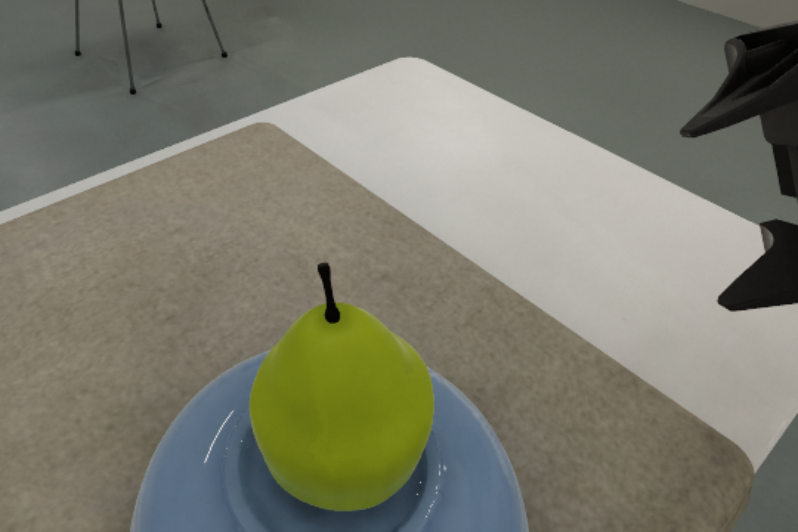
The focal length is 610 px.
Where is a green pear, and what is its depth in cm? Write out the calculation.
Position in the image: (322, 405)
Endpoints: (292, 495), (388, 328)
Span in pixels = √((388 − 292)² + (495 − 328)²) = 193 px
True span ≈ 6.9 cm
Depth = focal length × true span / span in pixels = 610 × 6.9 / 193 = 21.8 cm
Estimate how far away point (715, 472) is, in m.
0.345
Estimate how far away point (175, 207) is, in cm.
50.2
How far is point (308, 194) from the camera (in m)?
0.519
